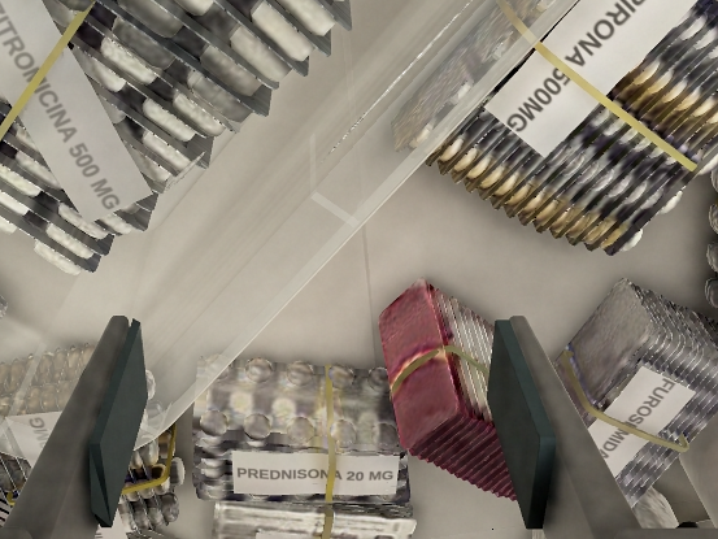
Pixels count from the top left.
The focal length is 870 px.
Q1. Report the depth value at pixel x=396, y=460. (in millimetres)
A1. 361

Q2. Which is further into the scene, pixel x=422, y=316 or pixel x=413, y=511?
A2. pixel x=413, y=511

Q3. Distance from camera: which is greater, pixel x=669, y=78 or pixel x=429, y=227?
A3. pixel x=429, y=227

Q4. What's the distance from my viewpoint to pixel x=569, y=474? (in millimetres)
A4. 150

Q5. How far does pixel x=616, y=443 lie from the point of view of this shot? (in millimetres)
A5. 362

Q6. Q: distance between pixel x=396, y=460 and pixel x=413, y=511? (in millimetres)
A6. 81

